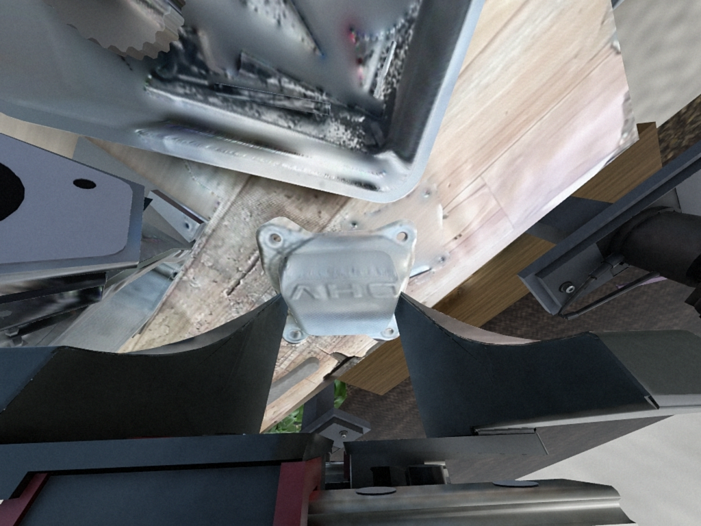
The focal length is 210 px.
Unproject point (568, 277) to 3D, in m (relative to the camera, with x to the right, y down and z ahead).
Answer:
(0.269, 0.017, 0.255)

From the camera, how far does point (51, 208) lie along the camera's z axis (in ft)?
0.286

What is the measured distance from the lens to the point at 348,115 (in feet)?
0.563

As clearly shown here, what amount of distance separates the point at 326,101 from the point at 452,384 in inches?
8.05

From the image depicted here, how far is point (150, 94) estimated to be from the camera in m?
0.157

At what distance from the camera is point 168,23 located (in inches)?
5.34

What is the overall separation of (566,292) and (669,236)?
9.3cm

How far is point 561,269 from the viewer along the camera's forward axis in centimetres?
24.9

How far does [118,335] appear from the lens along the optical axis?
21.5 centimetres

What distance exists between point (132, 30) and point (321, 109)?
124 millimetres

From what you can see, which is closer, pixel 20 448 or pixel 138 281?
pixel 20 448

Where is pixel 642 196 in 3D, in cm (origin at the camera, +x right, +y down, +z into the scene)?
(31.7, -7.3, 22.5)

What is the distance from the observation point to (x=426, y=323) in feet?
0.306

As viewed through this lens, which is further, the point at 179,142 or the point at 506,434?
the point at 179,142

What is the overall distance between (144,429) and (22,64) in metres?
0.244

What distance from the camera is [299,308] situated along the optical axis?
4.99 inches

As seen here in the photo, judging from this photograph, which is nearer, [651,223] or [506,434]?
[506,434]
